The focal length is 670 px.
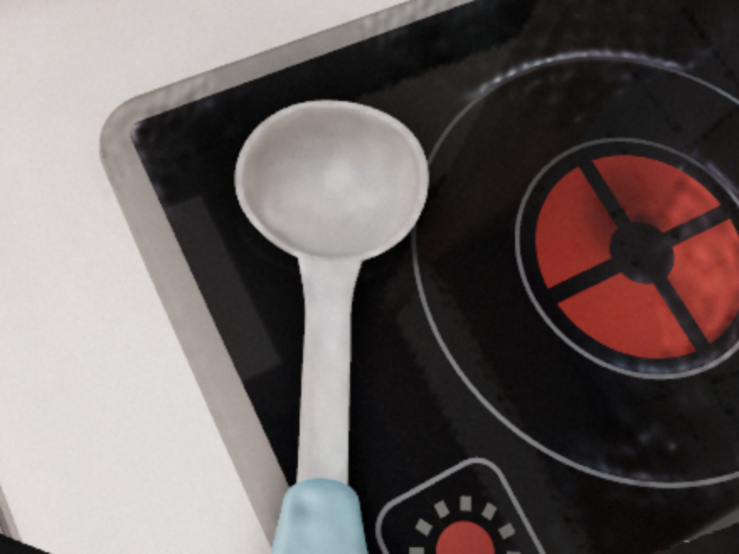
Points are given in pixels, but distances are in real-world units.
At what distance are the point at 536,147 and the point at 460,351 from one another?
2.18 inches

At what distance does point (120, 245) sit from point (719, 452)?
0.454ft

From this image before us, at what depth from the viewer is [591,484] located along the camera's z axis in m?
0.140

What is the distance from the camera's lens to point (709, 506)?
0.142 metres

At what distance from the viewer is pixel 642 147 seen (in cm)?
17.1

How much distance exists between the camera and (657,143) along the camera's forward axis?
6.75 inches

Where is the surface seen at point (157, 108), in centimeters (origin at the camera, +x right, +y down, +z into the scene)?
(-4.9, -3.9, 15.5)

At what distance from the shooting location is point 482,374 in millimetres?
145

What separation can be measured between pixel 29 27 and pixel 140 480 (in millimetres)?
112

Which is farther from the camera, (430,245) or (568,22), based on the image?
(568,22)

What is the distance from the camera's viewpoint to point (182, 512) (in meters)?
0.130

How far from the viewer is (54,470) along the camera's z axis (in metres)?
0.129

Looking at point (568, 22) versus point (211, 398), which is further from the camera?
point (568, 22)

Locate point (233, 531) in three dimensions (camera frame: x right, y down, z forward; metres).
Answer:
(-0.027, 0.051, 0.130)

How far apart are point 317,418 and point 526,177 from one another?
77mm

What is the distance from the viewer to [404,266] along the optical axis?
0.150m

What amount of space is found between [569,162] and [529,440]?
68 millimetres

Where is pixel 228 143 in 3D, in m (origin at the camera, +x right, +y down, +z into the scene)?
(-0.033, -0.030, 0.154)

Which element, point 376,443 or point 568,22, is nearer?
point 376,443

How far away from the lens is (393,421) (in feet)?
0.453

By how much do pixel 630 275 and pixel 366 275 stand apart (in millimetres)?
62
